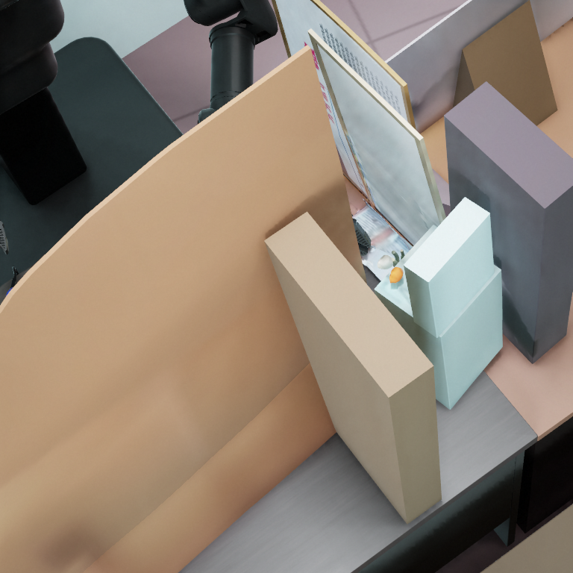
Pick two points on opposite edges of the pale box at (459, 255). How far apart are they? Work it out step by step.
True size ≈ 18.3 cm
Edge pixels: (411, 311), (490, 221)
Apparent size = sqrt((490 - 411)^2 + (311 - 221)^2) = 120 px
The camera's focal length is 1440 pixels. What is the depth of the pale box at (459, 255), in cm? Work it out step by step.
Depth = focal length * true size / apparent size = 1440 * 18.3 / 120 = 219.6 cm
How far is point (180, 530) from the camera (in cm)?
228.5
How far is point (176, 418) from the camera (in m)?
2.058
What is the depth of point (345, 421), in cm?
224.4
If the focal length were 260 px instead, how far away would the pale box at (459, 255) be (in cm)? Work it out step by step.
Depth = focal length * true size / apparent size = 260 * 18.3 / 120 = 39.6 cm
